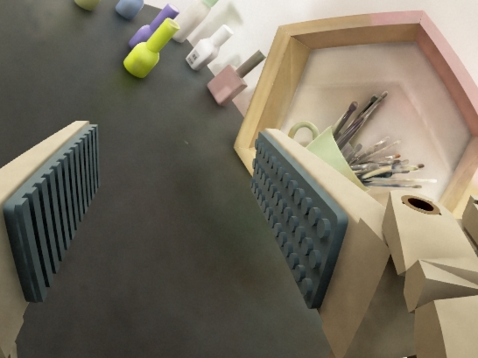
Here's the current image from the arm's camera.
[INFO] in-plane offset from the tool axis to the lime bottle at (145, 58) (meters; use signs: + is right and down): (-0.03, -0.03)
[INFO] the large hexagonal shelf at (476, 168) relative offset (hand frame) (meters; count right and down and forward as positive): (0.29, 0.05, 0.13)
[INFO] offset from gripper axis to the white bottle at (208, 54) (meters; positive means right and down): (0.04, -0.03)
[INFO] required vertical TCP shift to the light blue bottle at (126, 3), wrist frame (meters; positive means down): -0.10
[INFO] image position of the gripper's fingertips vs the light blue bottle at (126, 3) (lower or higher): lower
